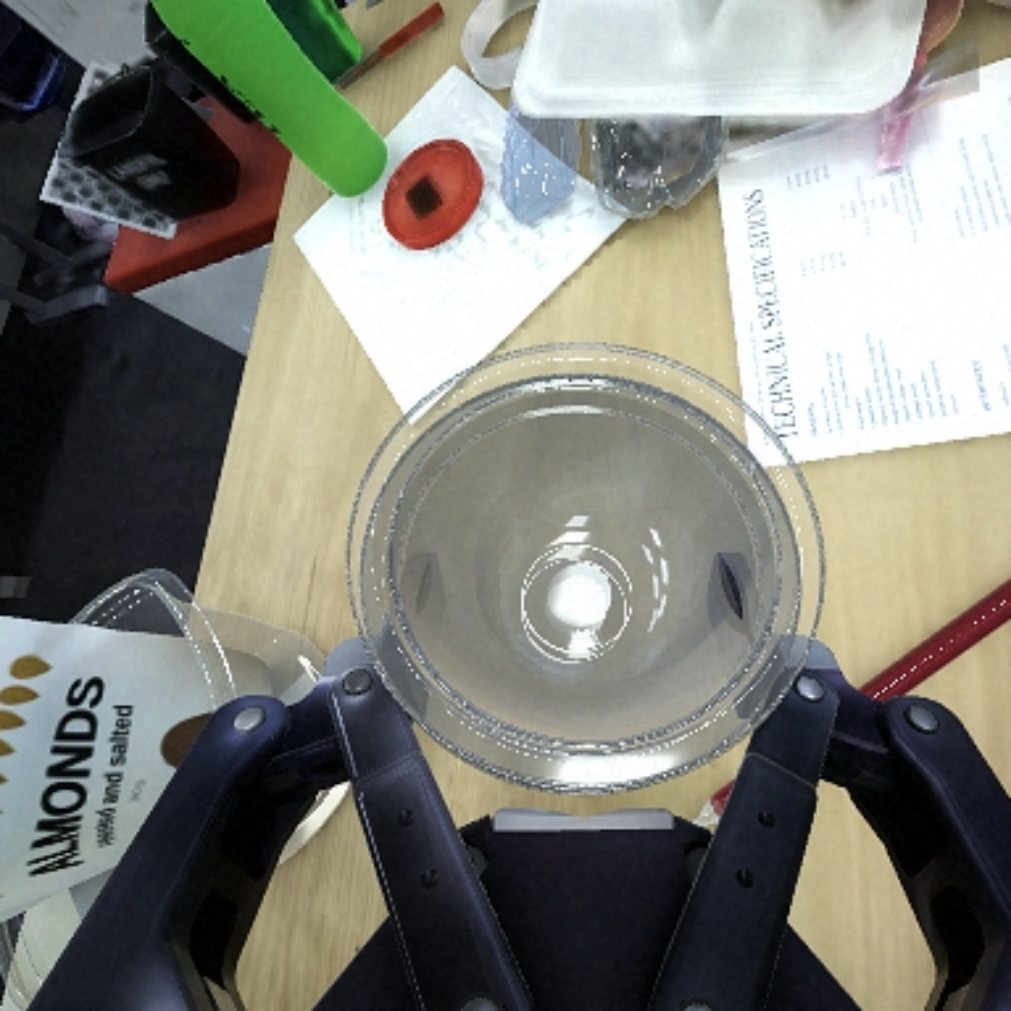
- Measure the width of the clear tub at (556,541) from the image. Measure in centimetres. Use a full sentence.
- The true width of the clear tub at (556,541) is 9.4 centimetres.
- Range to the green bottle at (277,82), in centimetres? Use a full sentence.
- Seen from the camera, the green bottle at (277,82) lies at a depth of 38.2 centimetres.
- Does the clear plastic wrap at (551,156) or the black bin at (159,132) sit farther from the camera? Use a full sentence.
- Of the clear plastic wrap at (551,156) and the black bin at (159,132), the one sitting further away is the black bin.
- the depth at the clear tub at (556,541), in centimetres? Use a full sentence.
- The clear tub at (556,541) sits 16.1 centimetres from the camera.
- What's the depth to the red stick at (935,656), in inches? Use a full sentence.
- The red stick at (935,656) appears at a camera distance of 8.7 inches.
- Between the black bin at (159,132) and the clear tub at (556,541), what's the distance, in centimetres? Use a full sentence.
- The straight-line distance between the black bin at (159,132) and the clear tub at (556,541) is 107.0 centimetres.
